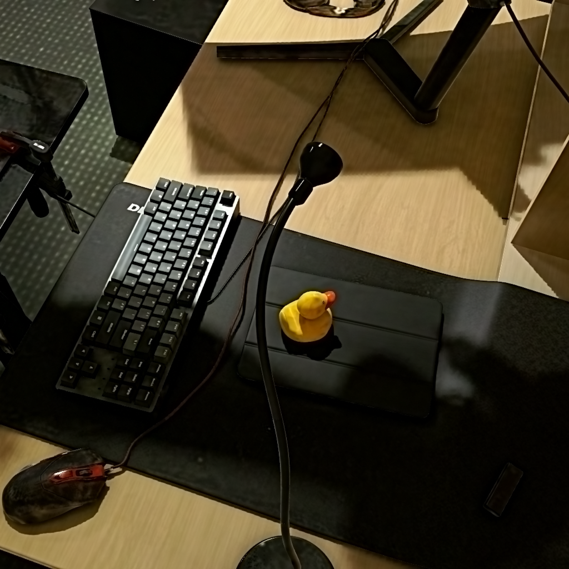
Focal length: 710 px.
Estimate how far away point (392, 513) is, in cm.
84.4
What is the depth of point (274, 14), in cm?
131.9
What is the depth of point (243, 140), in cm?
115.1
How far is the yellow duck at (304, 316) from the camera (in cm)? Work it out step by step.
Actual size ≈ 7.1 cm
Opposite edges: (278, 316), (332, 316)
Size in the image = 332 − 278 = 54 px
Distance = focal length × actual size / size in the image = 710 × 7.1 / 54 = 93.4 cm
